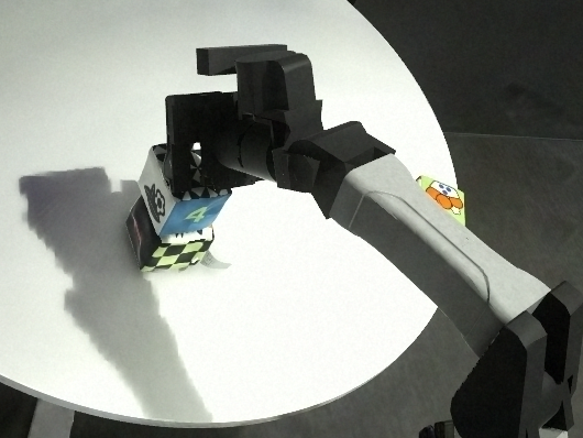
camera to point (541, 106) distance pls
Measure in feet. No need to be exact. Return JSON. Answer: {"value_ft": 9}
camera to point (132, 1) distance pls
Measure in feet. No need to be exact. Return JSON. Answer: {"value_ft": 4}
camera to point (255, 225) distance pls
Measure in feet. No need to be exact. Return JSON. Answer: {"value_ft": 4}
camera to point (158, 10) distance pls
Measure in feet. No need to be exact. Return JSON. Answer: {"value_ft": 4}
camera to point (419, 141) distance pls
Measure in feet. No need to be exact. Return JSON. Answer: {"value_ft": 5}
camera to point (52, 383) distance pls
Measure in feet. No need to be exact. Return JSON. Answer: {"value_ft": 3}
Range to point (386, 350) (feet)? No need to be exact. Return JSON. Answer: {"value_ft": 4}
